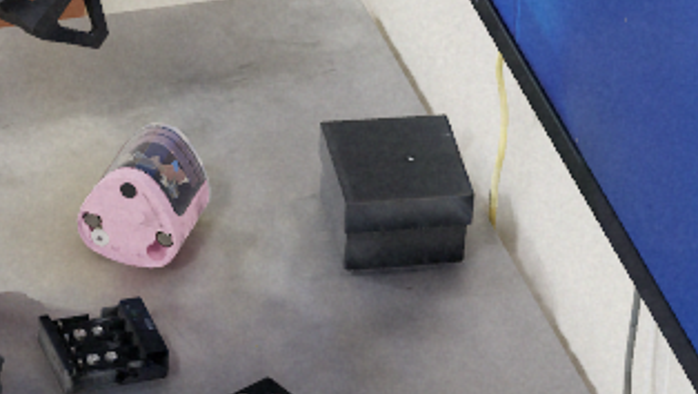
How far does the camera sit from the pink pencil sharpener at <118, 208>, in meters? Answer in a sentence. The depth is 3.95 metres.
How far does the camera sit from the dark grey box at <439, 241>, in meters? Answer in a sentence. The depth is 3.99 metres.
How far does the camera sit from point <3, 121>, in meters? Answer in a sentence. The depth is 4.11 metres.
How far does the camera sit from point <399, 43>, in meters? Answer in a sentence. The depth is 4.26 metres.
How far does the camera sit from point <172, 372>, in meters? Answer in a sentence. The depth is 3.88 metres.
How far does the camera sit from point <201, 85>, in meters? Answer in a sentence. The depth is 4.16 metres.
